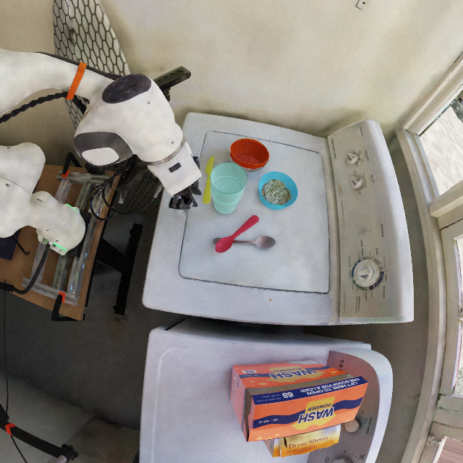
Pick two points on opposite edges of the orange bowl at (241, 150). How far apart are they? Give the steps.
Real size ≈ 11.7 cm
Edge pixels: (230, 154), (268, 154)
Apparent size = 268 − 230 = 38 px
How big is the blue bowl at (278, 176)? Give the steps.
Real size ≈ 11.7 cm
Edge pixels: (258, 190), (297, 190)
Apparent size = 297 − 258 = 39 px
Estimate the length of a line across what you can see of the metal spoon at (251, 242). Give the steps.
Real size ≈ 11.6 cm
Edge pixels: (232, 242), (275, 242)
Apparent size = 275 − 232 = 43 px
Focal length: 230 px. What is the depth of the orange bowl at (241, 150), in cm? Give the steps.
Distance = focal length × real size ÷ apparent size = 230 × 11.7 ÷ 38 = 70.8 cm
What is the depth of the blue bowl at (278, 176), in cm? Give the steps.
Distance = focal length × real size ÷ apparent size = 230 × 11.7 ÷ 39 = 69.0 cm
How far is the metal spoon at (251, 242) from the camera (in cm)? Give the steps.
Distance = focal length × real size ÷ apparent size = 230 × 11.6 ÷ 43 = 62.0 cm
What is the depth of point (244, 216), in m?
0.649
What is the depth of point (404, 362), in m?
0.547
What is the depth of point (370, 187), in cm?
59.9
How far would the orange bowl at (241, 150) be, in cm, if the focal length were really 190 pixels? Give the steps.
Distance = focal length × real size ÷ apparent size = 190 × 11.7 ÷ 38 = 58.5 cm
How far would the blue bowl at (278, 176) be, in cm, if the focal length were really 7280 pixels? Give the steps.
Distance = focal length × real size ÷ apparent size = 7280 × 11.7 ÷ 39 = 2184.0 cm
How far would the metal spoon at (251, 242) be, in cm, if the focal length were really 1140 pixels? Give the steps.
Distance = focal length × real size ÷ apparent size = 1140 × 11.6 ÷ 43 = 307.5 cm
